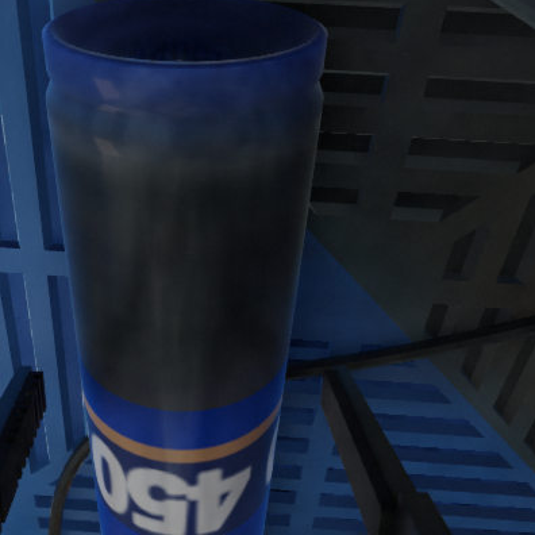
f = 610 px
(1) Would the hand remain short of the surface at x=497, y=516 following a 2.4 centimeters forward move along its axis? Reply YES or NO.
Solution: YES
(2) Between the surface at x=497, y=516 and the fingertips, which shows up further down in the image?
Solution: the surface at x=497, y=516
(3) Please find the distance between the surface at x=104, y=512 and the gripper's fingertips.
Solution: 5.7 centimeters
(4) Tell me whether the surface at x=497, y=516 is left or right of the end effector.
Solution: right
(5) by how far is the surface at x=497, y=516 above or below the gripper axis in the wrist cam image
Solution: down 10.2 centimeters
